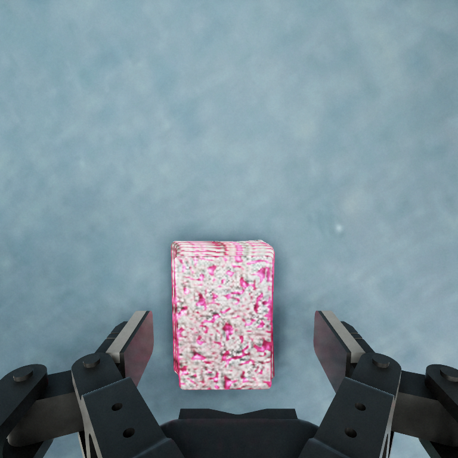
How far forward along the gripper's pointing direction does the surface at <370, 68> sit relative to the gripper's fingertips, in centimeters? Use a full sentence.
The fingertips would come level with the surface at <370, 68> after a forward move of 4.4 centimeters.
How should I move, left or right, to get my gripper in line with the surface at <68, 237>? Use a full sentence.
To reach the surface at <68, 237>, the hand has to go left.
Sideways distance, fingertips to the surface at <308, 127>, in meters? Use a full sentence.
The lateral move that lines the hand up with the surface at <308, 127> is 0.045 meters to the right.
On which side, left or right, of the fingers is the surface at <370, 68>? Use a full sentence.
To bring the tool in line with the surface at <370, 68>, nudge it right.
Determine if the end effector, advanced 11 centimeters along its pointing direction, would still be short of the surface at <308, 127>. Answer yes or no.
No.
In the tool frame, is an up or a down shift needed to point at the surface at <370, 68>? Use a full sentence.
In the gripper's own frame, the vertical direction toward the surface at <370, 68> is up.
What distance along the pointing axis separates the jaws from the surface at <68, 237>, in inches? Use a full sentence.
In the gripper's forward direction, the gap from the tips to the surface at <68, 237> measures 1.8 inches.
